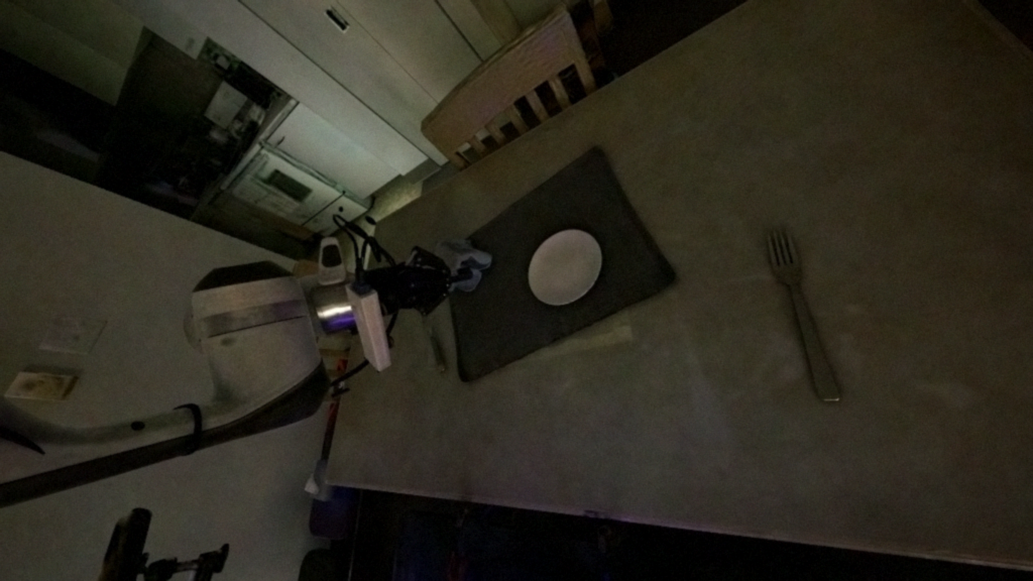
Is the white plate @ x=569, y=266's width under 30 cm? yep
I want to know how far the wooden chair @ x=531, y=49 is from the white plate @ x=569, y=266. about 49.9 cm
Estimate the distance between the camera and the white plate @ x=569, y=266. about 56.6 cm
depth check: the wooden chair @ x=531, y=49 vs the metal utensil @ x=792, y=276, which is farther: the wooden chair
